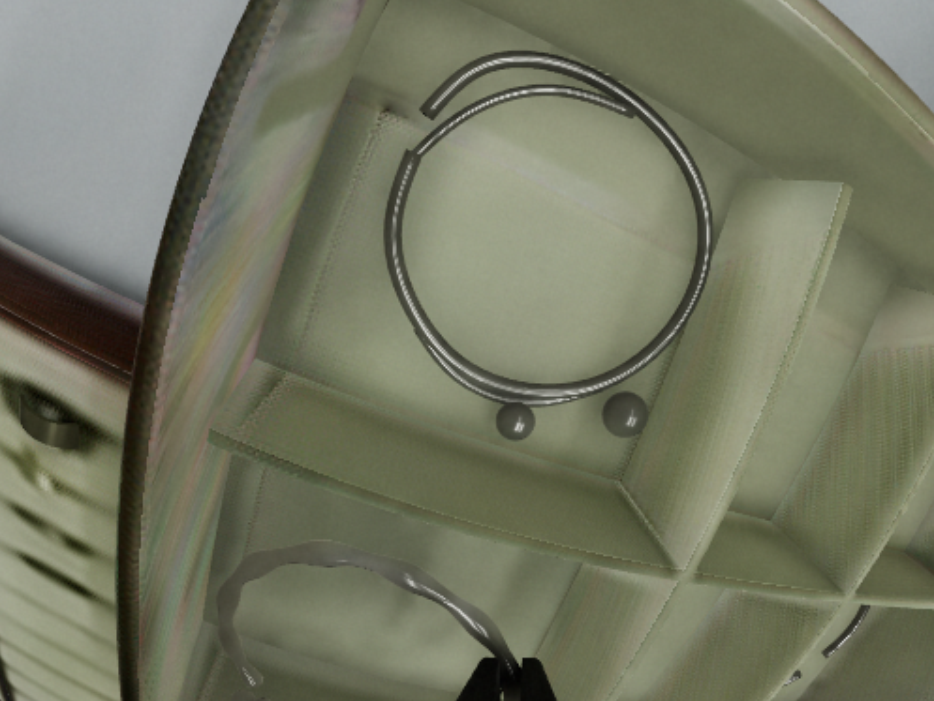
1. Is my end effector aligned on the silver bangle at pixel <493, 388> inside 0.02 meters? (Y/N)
N
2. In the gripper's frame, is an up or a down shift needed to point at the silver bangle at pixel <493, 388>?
up
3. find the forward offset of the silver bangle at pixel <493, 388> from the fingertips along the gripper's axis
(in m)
0.031 meters
